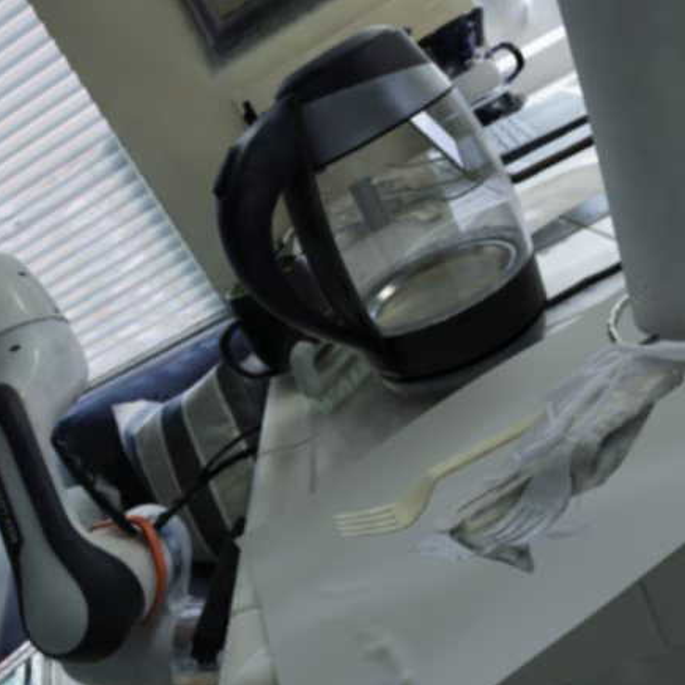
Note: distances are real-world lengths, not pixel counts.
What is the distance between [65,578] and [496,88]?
4.138 ft

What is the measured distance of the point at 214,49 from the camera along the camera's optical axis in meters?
1.331

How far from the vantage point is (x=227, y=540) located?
0.517 m

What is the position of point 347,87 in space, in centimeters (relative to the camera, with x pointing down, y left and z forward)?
(-15.5, -0.3, 32.2)

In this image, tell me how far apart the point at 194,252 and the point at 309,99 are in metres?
1.295

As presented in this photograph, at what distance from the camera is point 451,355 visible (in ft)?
1.234

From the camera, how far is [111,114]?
1.395 metres

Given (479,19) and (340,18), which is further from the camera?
(340,18)

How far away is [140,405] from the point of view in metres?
1.199

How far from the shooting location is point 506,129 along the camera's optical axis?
102.4cm

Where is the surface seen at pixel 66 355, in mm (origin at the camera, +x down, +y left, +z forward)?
(13, 288, 544)

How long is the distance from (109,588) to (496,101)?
122.6 centimetres

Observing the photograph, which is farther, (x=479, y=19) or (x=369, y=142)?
(x=479, y=19)

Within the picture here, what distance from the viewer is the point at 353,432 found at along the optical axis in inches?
16.56

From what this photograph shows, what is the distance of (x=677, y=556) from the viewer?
0.228 meters

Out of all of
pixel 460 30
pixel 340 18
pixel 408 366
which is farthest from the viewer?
pixel 340 18

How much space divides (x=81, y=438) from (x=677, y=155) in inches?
57.24
